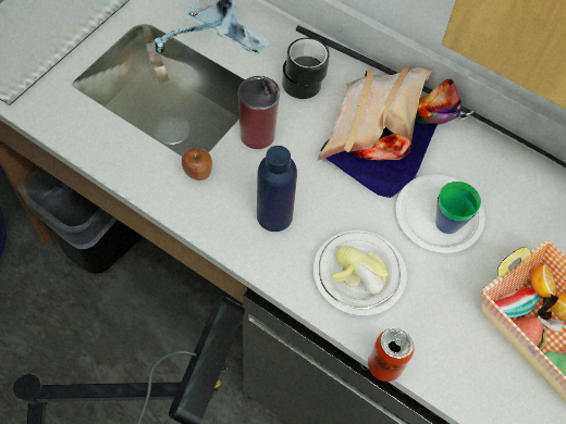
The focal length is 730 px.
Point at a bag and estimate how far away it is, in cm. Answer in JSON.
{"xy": [396, 104], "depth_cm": 155.4}
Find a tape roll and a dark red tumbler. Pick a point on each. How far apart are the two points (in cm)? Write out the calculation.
Tape roll: at (311, 45), depth ≈ 159.0 cm
Dark red tumbler: at (261, 120), depth ≈ 146.4 cm
Gap in the image plane ≈ 20.8 cm
Depth gap = 159.0 - 146.4 = 12.6 cm
Total distance = √(gap in the image plane² + depth gap²) = √(20.8² + 12.6²) = 24.3 cm
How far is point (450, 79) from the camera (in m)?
1.532
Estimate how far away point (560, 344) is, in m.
1.362
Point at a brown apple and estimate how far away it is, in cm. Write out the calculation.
Location: (194, 166)
Edges: (197, 147), (197, 180)
Span in pixels = 180 - 147 = 33 px
True span ≈ 6.6 cm
Depth = focal length · true span / span in pixels = 730 · 6.6 / 33 = 146.0 cm
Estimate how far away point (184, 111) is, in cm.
178.6
